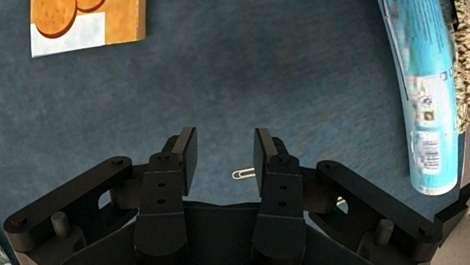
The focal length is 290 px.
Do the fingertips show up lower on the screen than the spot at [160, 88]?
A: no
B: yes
B
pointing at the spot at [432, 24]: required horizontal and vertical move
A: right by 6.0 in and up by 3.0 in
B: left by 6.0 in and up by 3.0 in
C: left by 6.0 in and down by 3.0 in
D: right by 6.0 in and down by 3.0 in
A
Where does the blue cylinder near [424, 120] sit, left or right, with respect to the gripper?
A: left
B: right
B
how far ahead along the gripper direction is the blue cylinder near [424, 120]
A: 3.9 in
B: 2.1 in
B
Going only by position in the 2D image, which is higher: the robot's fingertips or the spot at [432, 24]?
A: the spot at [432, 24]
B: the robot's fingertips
A
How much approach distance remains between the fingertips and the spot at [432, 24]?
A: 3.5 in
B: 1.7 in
B
